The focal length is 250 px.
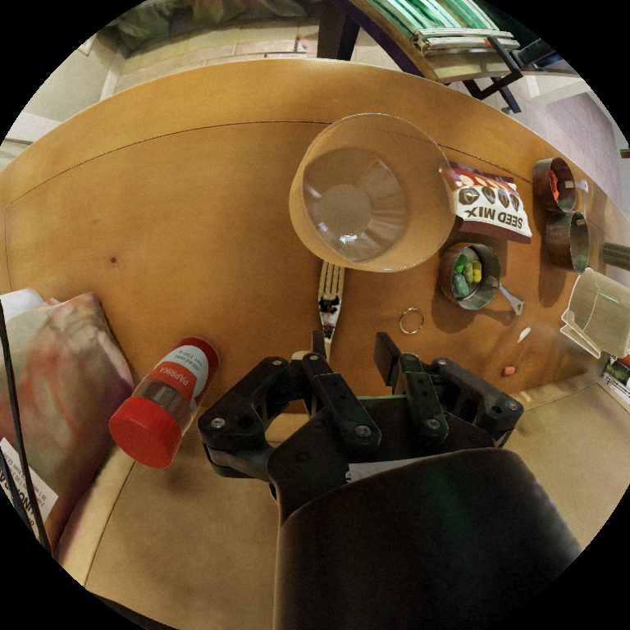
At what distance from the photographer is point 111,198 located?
0.581 feet

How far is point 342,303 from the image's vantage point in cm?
22.9

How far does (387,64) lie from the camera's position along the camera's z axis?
2.417ft

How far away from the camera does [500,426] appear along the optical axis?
0.075 metres

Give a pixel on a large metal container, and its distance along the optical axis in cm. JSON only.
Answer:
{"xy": [561, 247], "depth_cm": 18.1}

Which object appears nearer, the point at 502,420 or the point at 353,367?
the point at 502,420

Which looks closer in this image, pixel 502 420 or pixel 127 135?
pixel 502 420

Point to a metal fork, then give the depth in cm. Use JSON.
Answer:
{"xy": [331, 307], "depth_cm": 22.6}

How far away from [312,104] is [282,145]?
0.051 metres

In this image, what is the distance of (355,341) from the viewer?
242mm

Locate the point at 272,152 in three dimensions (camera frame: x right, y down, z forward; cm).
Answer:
(-3.7, -14.1, 18.0)

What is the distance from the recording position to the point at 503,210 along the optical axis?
0.542 feet

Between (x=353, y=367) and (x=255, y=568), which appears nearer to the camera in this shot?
(x=255, y=568)

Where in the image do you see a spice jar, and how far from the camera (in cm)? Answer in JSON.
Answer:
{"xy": [175, 385], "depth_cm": 15.7}

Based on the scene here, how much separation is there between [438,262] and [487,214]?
70mm

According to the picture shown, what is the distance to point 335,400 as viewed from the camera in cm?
8.4

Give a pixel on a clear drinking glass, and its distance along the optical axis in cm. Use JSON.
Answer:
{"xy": [363, 184], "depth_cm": 18.4}

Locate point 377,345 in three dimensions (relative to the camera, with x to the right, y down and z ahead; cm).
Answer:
(4.3, 2.1, 16.2)

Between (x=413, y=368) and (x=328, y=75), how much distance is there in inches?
10.17

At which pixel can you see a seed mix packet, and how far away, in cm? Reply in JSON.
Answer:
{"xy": [481, 212], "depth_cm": 16.9}

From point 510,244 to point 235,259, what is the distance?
0.986ft

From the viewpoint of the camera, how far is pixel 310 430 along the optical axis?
7.8cm
